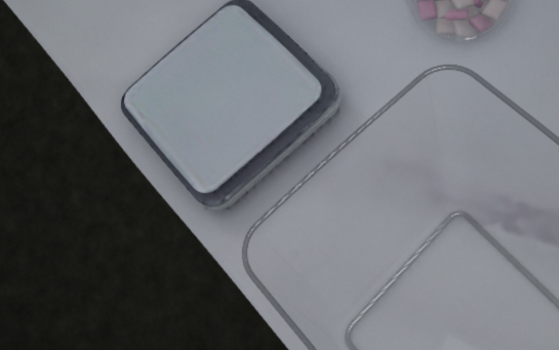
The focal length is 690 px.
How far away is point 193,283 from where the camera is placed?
1.22m

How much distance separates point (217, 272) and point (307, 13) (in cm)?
77.4

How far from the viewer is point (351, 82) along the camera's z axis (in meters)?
0.48

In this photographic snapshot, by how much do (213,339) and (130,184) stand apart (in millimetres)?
342

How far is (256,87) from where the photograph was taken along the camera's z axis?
462mm

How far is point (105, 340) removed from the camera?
1.22 m

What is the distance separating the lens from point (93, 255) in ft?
4.21

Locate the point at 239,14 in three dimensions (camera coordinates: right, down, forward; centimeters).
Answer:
(-2.8, -11.2, 48.5)

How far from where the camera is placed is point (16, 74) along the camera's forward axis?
147.6 centimetres

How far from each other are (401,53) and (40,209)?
3.419 ft

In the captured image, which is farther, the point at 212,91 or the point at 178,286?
the point at 178,286

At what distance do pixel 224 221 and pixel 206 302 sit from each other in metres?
0.76

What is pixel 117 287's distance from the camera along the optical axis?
1250mm

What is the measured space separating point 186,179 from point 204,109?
50 mm

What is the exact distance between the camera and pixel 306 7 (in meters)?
0.51

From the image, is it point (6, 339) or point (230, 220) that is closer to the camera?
point (230, 220)

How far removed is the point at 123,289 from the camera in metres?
1.25

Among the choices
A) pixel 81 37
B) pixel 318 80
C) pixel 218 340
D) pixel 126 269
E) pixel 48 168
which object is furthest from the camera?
pixel 48 168

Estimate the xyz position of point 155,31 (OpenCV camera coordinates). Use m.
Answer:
(-0.096, -0.111, 0.534)

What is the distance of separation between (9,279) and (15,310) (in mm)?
63

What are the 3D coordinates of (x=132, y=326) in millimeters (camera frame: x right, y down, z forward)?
(-258, 267, 1218)

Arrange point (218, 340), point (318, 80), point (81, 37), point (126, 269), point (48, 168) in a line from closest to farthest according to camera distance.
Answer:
point (318, 80)
point (81, 37)
point (218, 340)
point (126, 269)
point (48, 168)

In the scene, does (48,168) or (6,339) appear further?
(48,168)
